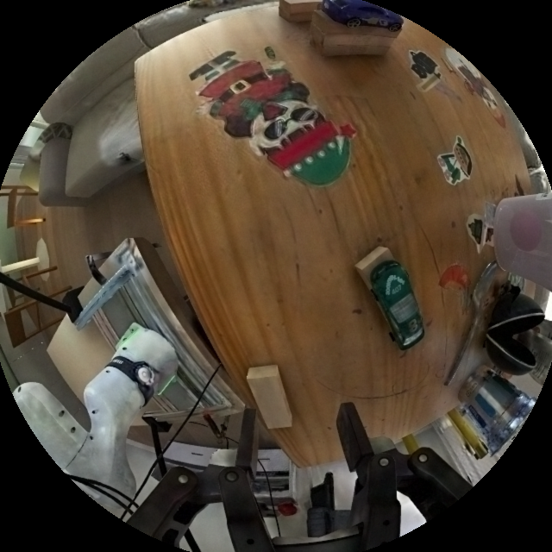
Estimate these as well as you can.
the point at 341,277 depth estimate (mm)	138
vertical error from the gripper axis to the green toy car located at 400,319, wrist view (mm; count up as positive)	49
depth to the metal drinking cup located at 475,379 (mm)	147
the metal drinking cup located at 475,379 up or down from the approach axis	down
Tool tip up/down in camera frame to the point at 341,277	up
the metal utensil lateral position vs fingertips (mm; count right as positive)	209
